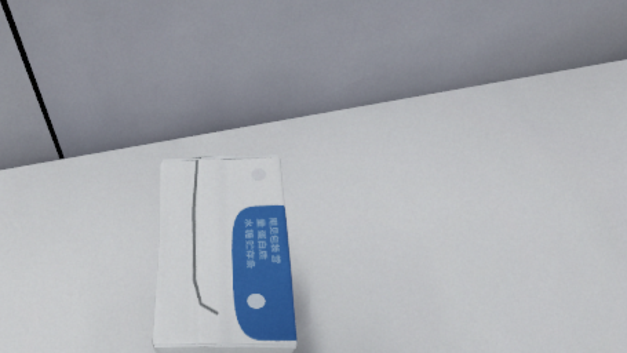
point (87, 317) depth	21 centimetres
point (469, 40) distance from lens	32 centimetres
point (193, 222) camera distance	14 centimetres
farther from lens, point (437, 294) or point (164, 199)	point (437, 294)
